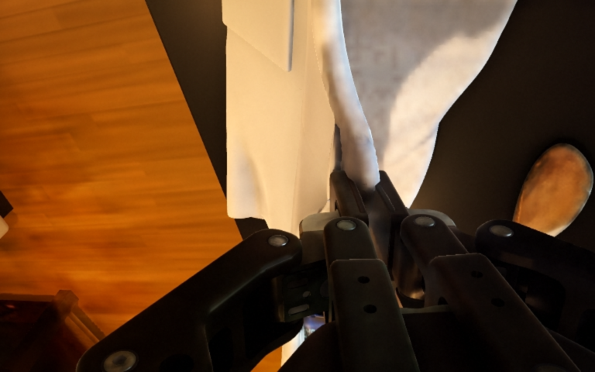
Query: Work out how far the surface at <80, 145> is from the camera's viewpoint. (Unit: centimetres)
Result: Roughly 143 cm.
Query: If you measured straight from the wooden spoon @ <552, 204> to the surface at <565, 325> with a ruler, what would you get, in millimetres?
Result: Roughly 230 mm.
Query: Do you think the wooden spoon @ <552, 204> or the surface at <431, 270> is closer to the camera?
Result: The surface at <431, 270>.
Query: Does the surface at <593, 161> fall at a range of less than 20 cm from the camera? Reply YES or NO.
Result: NO.
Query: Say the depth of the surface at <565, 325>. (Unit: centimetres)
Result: Roughly 11 cm.
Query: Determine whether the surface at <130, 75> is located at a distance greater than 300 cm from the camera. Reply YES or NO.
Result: NO.
